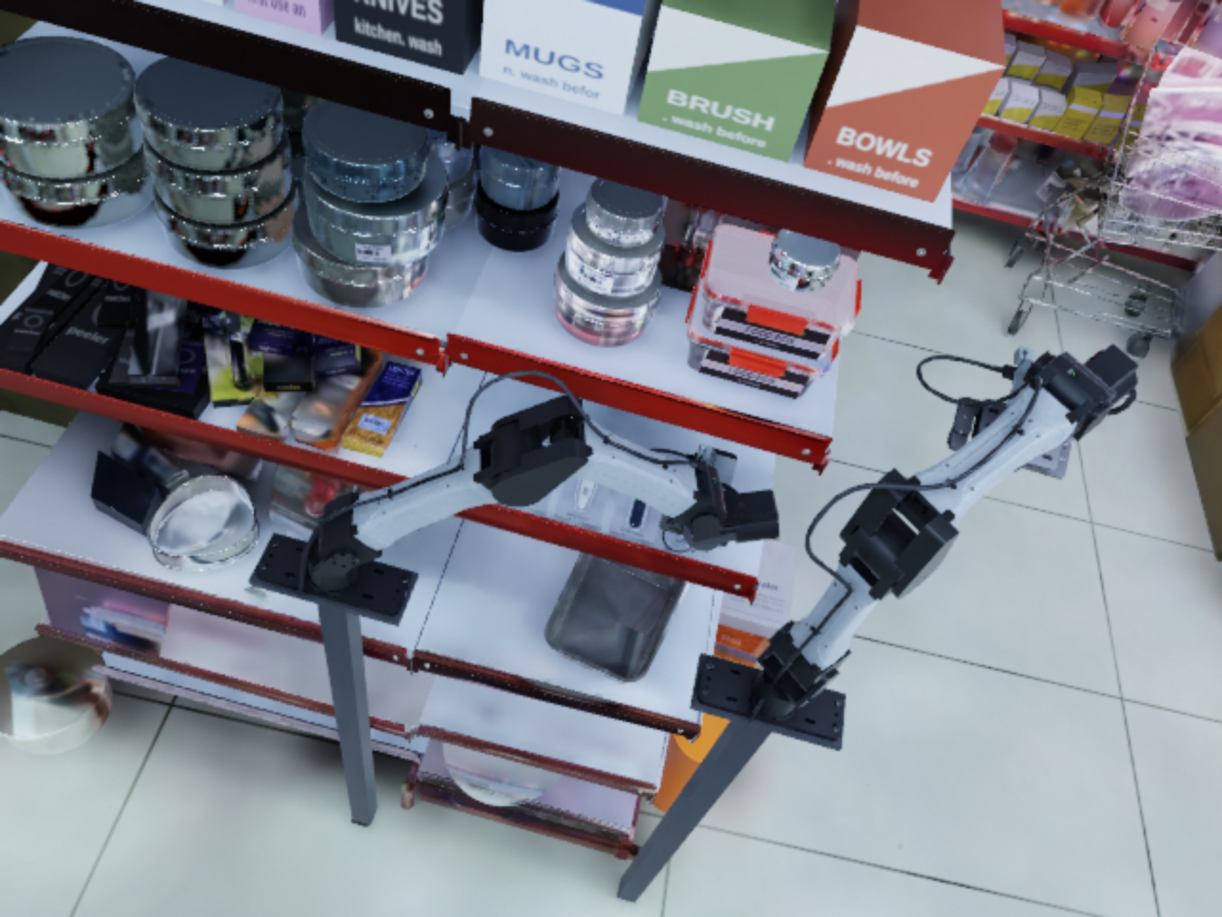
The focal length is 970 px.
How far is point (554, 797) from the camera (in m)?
2.172
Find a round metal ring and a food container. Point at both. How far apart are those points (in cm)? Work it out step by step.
Round metal ring: at (201, 505), depth ≈ 175.1 cm
Food container: at (760, 358), depth ≈ 117.1 cm
Difference in the image plane ≈ 93.8 cm
Depth difference = 175.1 - 117.1 = 58.0 cm
Distance = √(difference in the image plane² + depth difference²) = √(93.8² + 58.0²) = 110.3 cm
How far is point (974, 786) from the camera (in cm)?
247.9
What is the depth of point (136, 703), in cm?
225.5
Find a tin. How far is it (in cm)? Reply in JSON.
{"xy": [25, 193], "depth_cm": 115.7}
